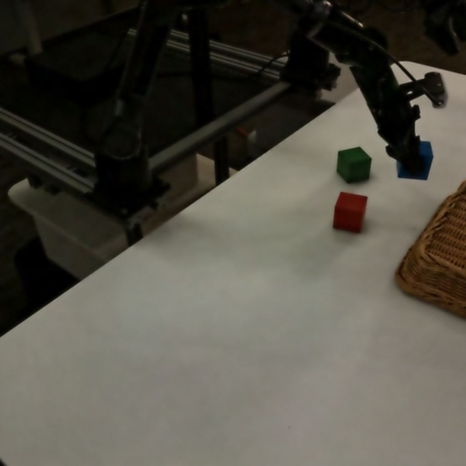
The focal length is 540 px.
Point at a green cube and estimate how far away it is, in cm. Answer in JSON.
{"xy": [353, 162], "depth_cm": 105.2}
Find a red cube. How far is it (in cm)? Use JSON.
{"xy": [346, 214], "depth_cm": 94.5}
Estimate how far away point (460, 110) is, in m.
1.303
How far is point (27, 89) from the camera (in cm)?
140.6
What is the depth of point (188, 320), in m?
0.820
